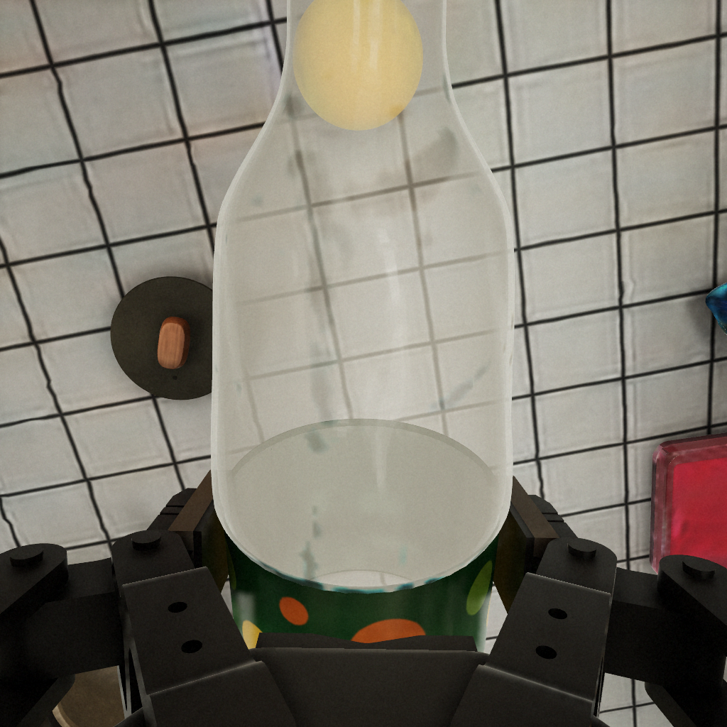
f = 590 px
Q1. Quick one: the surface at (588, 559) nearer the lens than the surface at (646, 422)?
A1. yes

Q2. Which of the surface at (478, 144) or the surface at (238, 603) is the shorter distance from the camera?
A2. the surface at (238, 603)

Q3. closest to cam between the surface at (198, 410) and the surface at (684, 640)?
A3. the surface at (684, 640)

